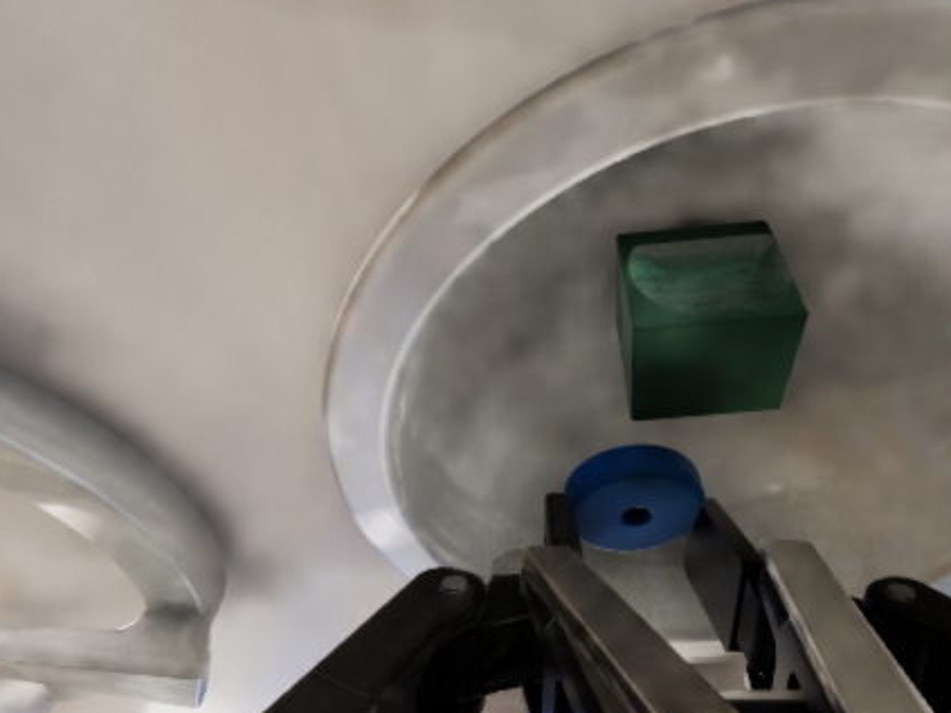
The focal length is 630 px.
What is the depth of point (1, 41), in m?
0.073
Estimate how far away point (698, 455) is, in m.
0.197
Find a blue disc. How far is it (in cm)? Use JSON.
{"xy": [644, 475], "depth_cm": 14.6}
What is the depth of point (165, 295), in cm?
9.7
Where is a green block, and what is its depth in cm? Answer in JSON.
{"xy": [698, 307], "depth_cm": 13.5}
